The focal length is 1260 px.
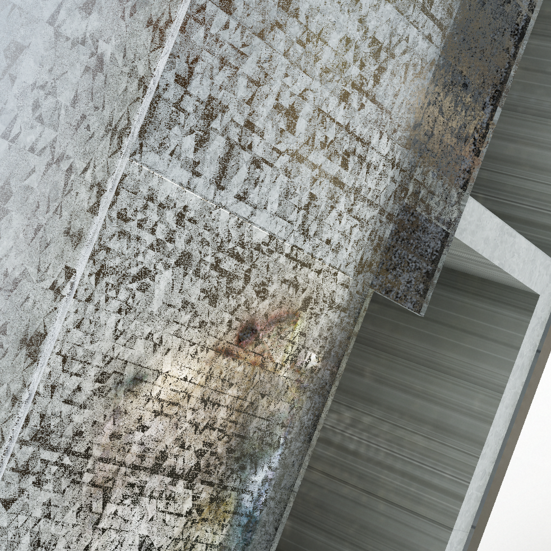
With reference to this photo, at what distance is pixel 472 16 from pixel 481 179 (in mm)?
711

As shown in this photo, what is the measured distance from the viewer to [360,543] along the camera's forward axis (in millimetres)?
2723

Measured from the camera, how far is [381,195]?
2.080m

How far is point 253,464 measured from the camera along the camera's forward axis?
6.484 ft

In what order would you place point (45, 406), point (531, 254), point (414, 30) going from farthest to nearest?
point (531, 254), point (414, 30), point (45, 406)

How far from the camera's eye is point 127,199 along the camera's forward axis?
160.6cm

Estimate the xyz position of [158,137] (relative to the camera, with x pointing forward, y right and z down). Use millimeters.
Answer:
(1635, -152, -179)

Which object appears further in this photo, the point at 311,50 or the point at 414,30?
the point at 414,30

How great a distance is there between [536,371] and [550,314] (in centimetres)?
12.8

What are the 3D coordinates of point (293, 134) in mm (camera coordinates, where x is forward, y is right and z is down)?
(1838, 26, -205)

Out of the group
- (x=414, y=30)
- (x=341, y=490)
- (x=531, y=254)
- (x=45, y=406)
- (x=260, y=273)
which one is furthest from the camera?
(x=341, y=490)

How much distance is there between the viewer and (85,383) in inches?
64.88

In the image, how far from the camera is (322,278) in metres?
1.991

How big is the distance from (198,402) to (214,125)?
0.411 meters

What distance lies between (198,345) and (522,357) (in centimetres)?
107.7

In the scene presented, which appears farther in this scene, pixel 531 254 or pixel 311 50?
pixel 531 254

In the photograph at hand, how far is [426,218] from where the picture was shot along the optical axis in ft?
7.256

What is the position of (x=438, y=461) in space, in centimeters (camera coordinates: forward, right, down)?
(267.5, 34.6, 39.4)

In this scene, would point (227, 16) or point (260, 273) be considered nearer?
point (227, 16)

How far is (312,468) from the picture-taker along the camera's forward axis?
283.6 cm

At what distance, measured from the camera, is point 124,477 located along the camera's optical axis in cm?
175.7

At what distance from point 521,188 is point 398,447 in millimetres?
623

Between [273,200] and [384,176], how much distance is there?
28.6 centimetres
